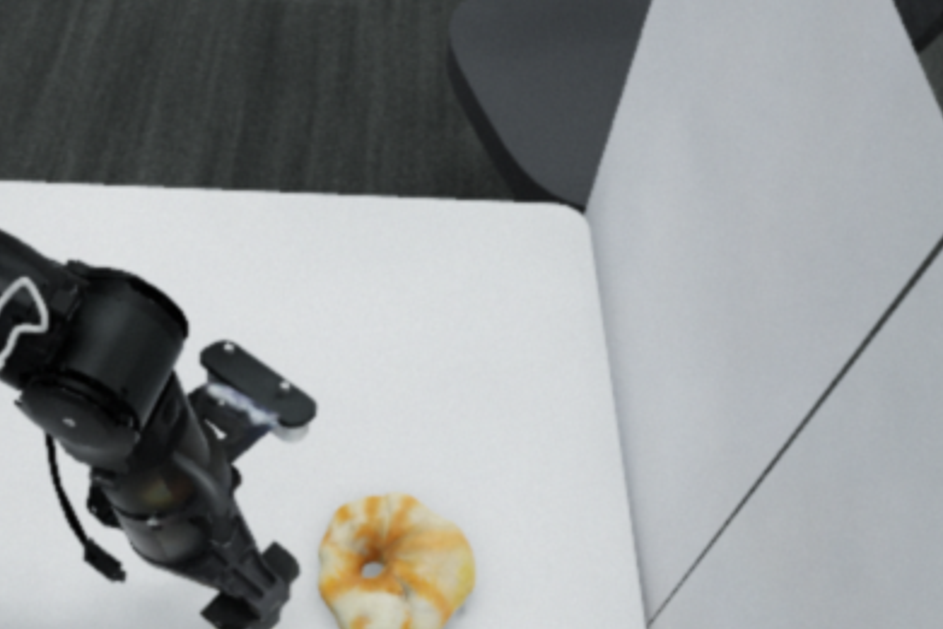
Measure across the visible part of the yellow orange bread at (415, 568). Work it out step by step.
Actual span ≈ 10.8 cm
Edges: (320, 568), (474, 568)
Apparent span = 474 - 320 = 154 px
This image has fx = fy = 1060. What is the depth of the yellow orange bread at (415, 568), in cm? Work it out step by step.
Depth = focal length * actual span / apparent span = 1060 * 10.8 / 154 = 74.3 cm
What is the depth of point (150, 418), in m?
0.48
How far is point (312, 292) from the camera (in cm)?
90.9
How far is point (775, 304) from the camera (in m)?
0.55
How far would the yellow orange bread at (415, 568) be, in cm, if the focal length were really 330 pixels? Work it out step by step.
Depth = focal length * actual span / apparent span = 330 * 10.8 / 154 = 23.1 cm
